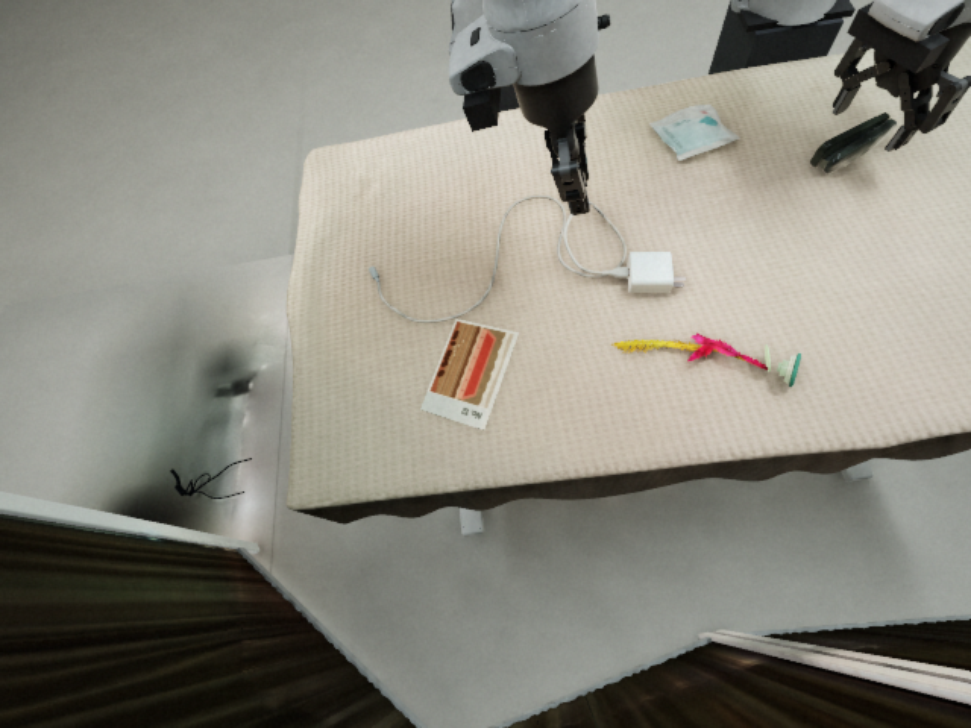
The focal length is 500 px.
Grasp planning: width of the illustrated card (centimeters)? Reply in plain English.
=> The real width of the illustrated card is roughly 8.3 cm.
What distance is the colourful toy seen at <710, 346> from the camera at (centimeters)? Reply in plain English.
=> The distance between the lens and the colourful toy seen at <710, 346> is 58.4 cm.
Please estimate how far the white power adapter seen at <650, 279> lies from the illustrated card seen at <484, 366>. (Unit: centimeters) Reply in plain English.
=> The Euclidean distance from the white power adapter seen at <650, 279> to the illustrated card seen at <484, 366> measures 23.3 cm.
